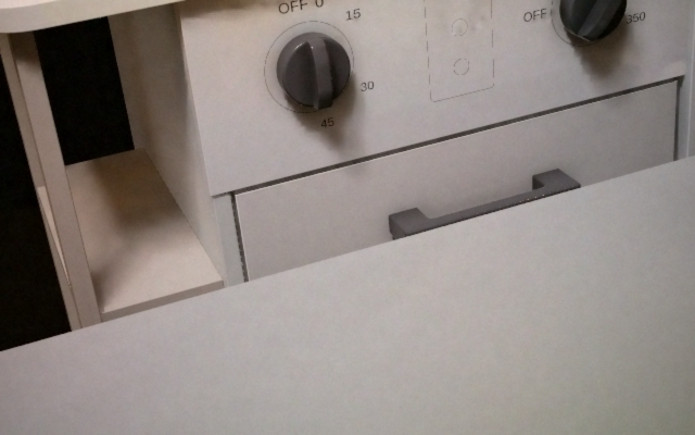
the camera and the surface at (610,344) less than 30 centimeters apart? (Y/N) N
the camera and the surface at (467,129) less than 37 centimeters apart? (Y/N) N
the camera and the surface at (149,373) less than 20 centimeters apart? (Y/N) N
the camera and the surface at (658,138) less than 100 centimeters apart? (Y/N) Y
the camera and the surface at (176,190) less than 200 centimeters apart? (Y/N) Y
